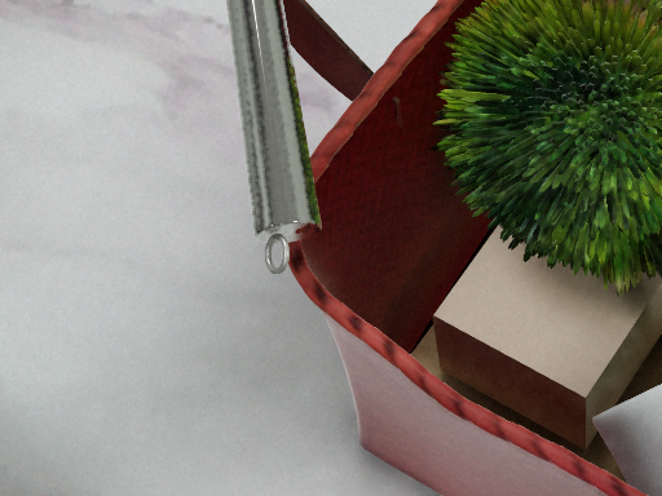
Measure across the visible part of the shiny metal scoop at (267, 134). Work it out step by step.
Physical size: about 1.9 cm
Opposite edges: (243, 138), (304, 130)
Apparent size = sqrt((304 - 243)^2 + (138 - 130)^2) = 62 px
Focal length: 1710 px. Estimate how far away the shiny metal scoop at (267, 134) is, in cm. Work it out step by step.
Distance = focal length * physical size / apparent size = 1710 * 1.9 / 62 = 52.4 cm
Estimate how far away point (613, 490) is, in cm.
49.6
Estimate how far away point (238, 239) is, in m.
0.755
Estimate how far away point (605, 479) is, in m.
0.498
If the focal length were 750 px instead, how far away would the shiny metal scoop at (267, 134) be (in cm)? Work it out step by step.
Distance = focal length * physical size / apparent size = 750 * 1.9 / 62 = 23.0 cm
